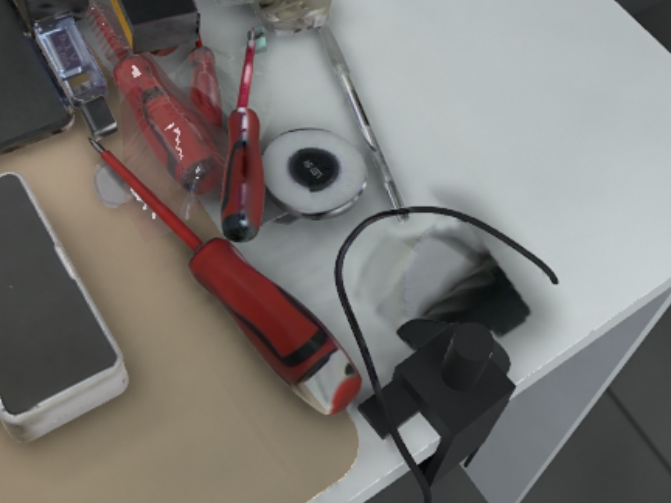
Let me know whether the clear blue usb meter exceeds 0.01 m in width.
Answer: Yes
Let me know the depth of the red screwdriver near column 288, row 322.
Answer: 0.491 m
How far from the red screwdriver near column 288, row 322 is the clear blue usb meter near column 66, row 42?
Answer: 0.227 m
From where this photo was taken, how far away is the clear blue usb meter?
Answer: 0.587 m
